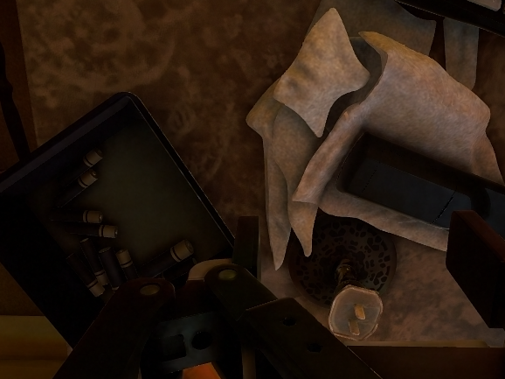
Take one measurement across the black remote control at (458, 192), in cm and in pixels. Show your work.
Real span: about 4.8 cm
Opposite edges: (443, 230), (467, 171)
Span in pixels = sqrt((467 - 443)^2 + (230 - 171)^2) = 64 px
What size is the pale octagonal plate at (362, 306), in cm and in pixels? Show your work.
Real span: about 3.6 cm
Opposite edges: (330, 306), (380, 319)
Span in pixels = sqrt((380 - 330)^2 + (319 - 306)^2) = 52 px
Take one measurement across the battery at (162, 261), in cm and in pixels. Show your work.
Real span: about 5.1 cm
Opposite edges: (141, 274), (192, 244)
Span in pixels = sqrt((192 - 141)^2 + (274 - 244)^2) = 59 px
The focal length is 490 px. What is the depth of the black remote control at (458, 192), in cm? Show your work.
Distance from the camera = focal length * real span / span in pixels = 490 * 4.8 / 64 = 36.8 cm
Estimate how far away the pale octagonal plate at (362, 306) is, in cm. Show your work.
Distance from the camera = focal length * real span / span in pixels = 490 * 3.6 / 52 = 33.9 cm
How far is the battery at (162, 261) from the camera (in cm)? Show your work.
Distance from the camera = focal length * real span / span in pixels = 490 * 5.1 / 59 = 42.4 cm
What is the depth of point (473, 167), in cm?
38.4
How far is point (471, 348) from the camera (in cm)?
9.6
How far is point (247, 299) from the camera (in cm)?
10.9
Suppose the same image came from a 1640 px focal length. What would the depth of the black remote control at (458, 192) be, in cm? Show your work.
Distance from the camera = focal length * real span / span in pixels = 1640 * 4.8 / 64 = 123.0 cm
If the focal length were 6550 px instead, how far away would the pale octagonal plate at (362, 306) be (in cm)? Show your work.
Distance from the camera = focal length * real span / span in pixels = 6550 * 3.6 / 52 = 453.5 cm
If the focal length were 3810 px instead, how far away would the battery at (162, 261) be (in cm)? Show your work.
Distance from the camera = focal length * real span / span in pixels = 3810 * 5.1 / 59 = 329.3 cm
